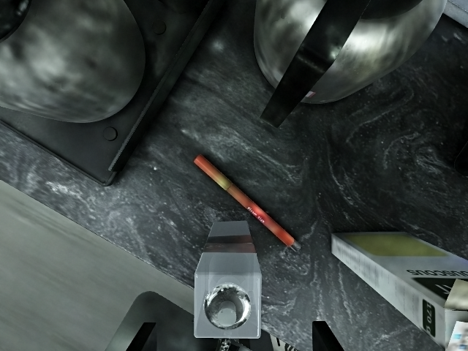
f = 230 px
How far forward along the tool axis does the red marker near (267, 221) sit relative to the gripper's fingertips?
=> 14.9 cm.
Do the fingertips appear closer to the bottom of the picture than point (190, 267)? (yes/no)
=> Yes.
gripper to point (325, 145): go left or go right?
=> Right, I think.
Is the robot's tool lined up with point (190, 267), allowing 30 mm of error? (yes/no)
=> No.
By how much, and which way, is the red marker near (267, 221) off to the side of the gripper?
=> Roughly 4.2 cm to the right.
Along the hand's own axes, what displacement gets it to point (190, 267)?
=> It's 5.9 cm to the left, 2.4 cm down and 16.8 cm forward in the gripper's frame.
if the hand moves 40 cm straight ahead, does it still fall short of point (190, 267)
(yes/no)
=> No.
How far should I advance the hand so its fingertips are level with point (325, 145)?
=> 15.5 cm in the pointing direction.
